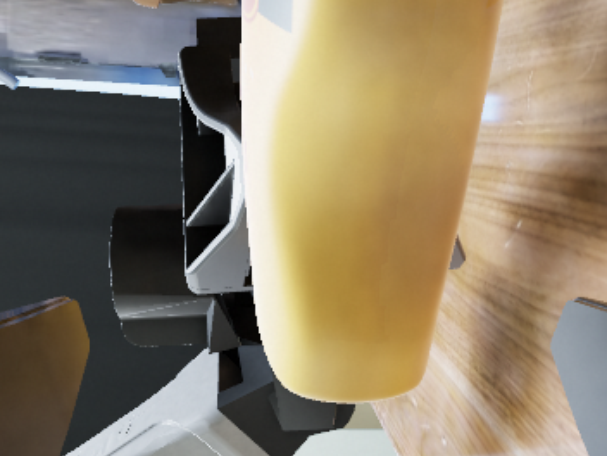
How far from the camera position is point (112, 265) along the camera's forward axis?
33.7cm

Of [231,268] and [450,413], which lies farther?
[450,413]

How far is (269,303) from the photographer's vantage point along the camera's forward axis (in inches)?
6.98

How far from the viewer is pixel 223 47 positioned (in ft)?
0.933

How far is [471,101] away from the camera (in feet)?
0.437

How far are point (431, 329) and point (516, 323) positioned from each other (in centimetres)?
21.7

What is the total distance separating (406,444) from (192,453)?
22.3 cm

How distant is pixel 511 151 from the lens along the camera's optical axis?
0.385 m

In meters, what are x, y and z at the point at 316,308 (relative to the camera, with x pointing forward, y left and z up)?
(0.162, -0.003, -0.018)

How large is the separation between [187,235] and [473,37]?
16.1 centimetres

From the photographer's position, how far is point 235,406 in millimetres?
378

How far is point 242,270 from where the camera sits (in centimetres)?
24.2

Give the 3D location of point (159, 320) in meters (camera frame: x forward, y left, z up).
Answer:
(0.364, 0.074, -0.047)

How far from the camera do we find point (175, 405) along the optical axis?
406 millimetres

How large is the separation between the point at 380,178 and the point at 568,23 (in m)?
0.228

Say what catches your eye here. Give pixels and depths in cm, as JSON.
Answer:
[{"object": "yellow mustard bottle", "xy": [345, 227], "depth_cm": 15.2}]
